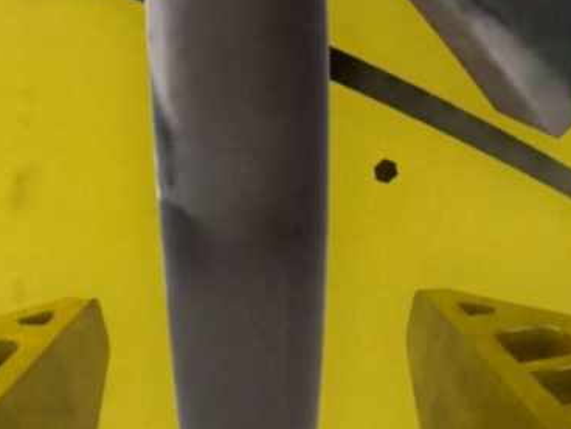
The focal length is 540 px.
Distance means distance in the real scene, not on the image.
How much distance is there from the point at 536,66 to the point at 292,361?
6.7 centimetres

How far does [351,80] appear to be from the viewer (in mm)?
104

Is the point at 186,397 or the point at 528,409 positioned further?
the point at 186,397

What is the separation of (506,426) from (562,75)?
0.208 ft

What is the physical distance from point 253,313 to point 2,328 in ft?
0.13

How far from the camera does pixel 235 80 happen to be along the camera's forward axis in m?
0.07

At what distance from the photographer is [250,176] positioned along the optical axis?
7.8cm

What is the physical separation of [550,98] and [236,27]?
2.32 inches

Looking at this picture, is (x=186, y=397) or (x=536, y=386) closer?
(x=536, y=386)

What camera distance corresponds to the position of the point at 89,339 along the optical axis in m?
0.09

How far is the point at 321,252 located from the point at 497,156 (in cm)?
4.9

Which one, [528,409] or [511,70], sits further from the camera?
[511,70]

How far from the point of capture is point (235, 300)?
0.09m

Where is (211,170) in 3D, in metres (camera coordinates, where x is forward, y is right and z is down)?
(0.078, -0.011, -0.006)

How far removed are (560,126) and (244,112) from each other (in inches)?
2.38

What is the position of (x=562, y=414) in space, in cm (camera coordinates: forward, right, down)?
(5.1, 3.0, 2.2)

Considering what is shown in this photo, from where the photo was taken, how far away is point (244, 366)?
89mm

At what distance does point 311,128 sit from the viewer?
81 mm

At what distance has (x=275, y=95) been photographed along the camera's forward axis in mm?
76

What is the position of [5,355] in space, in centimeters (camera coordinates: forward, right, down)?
(7.1, -4.1, 2.2)

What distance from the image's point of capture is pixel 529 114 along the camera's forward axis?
0.09 m
